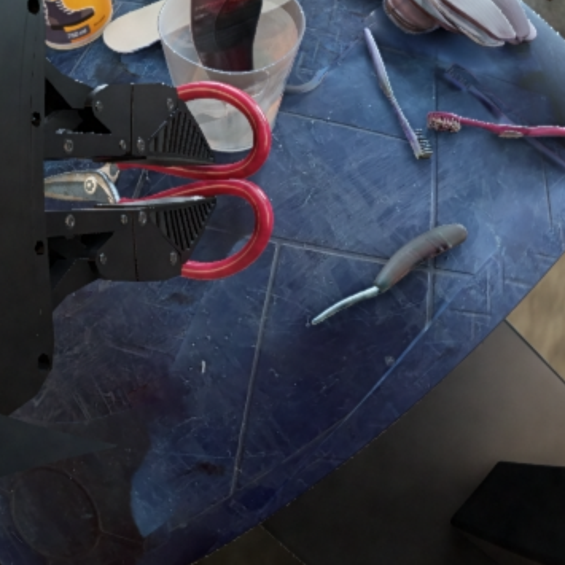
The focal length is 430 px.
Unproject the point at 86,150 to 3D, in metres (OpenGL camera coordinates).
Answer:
(-0.055, 0.034, -0.106)

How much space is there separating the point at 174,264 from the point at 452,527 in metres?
0.713

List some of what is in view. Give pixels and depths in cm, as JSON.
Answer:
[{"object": "purple toothbrush", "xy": [417, 145], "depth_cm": 36.5}, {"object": "pink toothbrush", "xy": [441, 123], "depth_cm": 37.8}, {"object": "red handled scissors", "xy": [102, 183], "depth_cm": 22.5}, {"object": "awl", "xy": [395, 266], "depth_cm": 32.7}]

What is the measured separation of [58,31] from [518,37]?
21.22 inches

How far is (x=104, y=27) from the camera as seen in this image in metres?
0.382

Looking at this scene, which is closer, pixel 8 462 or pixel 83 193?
pixel 8 462

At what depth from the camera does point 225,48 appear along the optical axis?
11.81 inches

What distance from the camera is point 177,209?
0.544 ft

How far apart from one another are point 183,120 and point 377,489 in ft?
2.161

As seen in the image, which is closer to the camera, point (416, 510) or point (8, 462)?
point (8, 462)

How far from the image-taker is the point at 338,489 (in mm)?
644

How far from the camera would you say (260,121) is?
0.607 feet

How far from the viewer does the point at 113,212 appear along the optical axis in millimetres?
122

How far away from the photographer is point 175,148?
16.0 cm

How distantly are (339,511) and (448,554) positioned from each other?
0.699 feet

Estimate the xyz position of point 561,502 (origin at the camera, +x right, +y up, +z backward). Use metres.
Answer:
(0.341, -0.307, -0.431)

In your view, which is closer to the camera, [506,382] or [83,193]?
[83,193]

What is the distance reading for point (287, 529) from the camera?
62.0cm
